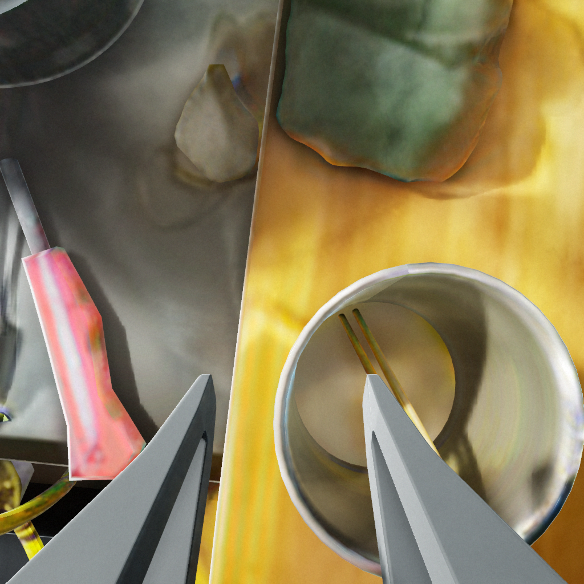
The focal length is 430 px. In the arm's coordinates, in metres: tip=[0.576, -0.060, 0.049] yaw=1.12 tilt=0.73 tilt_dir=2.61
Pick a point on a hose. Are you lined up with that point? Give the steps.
Hose: at (33, 511)
Where the gripper would land if it went straight down: (282, 369)
Gap right in the picture ≈ -0.222 m
Gap up in the picture ≈ -0.166 m
Picture right, in the arm's axes = (cos(yaw), sin(yaw)) = (cos(1.12), sin(1.12)) = (0.436, 0.900)
Picture up, in the arm's axes = (-sin(yaw), cos(yaw)) = (-0.900, 0.436)
Move = gap right × picture right + gap up × picture up = -0.222 × (0.436, 0.900) + (-0.166) × (-0.900, 0.436) = (0.053, -0.272) m
Target = tip + move = (0.576, -0.060) + (0.053, -0.272) = (0.629, -0.332) m
Length of the move = √(0.053² + (-0.272)²) = 0.277 m
Lined up (within 0.02 m)? 0.277 ≥ 0.02, so no
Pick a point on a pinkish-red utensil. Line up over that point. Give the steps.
Pinkish-red utensil: at (60, 307)
Where the gripper would land if it went straight down: (282, 369)
Gap right in the picture ≈ -0.142 m
Gap up in the picture ≈ 0.025 m
Picture right, in the arm's axes = (cos(yaw), sin(yaw)) = (cos(1.12), sin(1.12)) = (0.436, 0.900)
Picture up, in the arm's axes = (-sin(yaw), cos(yaw)) = (-0.900, 0.436)
Move = gap right × picture right + gap up × picture up = -0.142 × (0.436, 0.900) + 0.025 × (-0.900, 0.436) = (-0.084, -0.117) m
Target = tip + move = (0.576, -0.060) + (-0.084, -0.117) = (0.492, -0.177) m
Length of the move = √((-0.084)² + (-0.117)²) = 0.144 m
Lined up before moving (within 0.02 m)? 0.144 ≥ 0.02, so no
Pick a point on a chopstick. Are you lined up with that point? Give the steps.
Chopstick: at (357, 350)
Where the gripper would land if it went straight down: (282, 369)
Gap right in the picture ≈ 0.043 m
Gap up in the picture ≈ 0.000 m
Picture right, in the arm's axes = (cos(yaw), sin(yaw)) = (cos(1.12), sin(1.12)) = (0.436, 0.900)
Picture up, in the arm's axes = (-sin(yaw), cos(yaw)) = (-0.900, 0.436)
Move = gap right × picture right + gap up × picture up = 0.043 × (0.436, 0.900) + 0.000 × (-0.900, 0.436) = (0.019, 0.039) m
Target = tip + move = (0.576, -0.060) + (0.019, 0.039) = (0.595, -0.021) m
Length of the move = √(0.019² + 0.039²) = 0.043 m
Lined up (within 0.02 m)? 0.043 ≥ 0.02, so no
